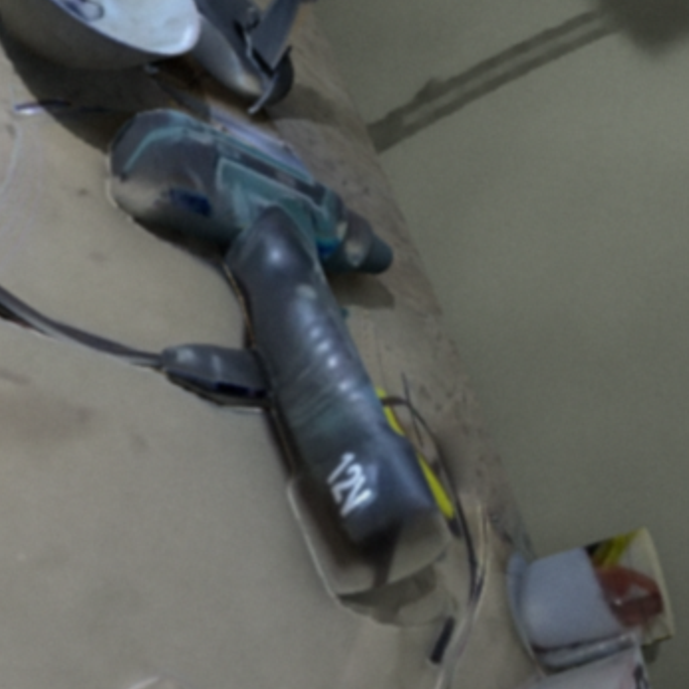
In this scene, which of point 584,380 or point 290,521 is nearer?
point 290,521

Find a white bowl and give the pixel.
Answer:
(90, 18)

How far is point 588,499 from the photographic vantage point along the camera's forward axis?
422 mm

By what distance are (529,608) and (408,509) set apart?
0.225m

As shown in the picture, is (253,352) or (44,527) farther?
(253,352)

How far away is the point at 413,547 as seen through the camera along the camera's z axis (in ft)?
0.586

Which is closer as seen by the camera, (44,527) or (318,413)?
(44,527)

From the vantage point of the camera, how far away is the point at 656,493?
390 mm

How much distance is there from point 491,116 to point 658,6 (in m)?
0.231

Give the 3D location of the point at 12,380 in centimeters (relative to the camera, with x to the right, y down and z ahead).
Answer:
(-9.3, 0.9, 12.6)

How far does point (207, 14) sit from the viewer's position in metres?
0.276

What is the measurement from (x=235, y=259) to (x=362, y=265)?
0.328ft

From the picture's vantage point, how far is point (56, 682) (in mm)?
97

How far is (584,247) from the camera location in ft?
1.439

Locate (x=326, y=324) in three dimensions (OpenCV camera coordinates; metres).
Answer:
(-0.007, -0.008, 0.211)

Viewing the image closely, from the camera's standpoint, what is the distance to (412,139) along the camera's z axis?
53.9cm

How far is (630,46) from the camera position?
41.6 cm

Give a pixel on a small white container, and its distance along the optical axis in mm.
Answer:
[624,588], 293 mm

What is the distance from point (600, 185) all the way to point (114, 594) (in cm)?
48.4

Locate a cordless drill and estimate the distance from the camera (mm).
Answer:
(366, 535), 180 mm
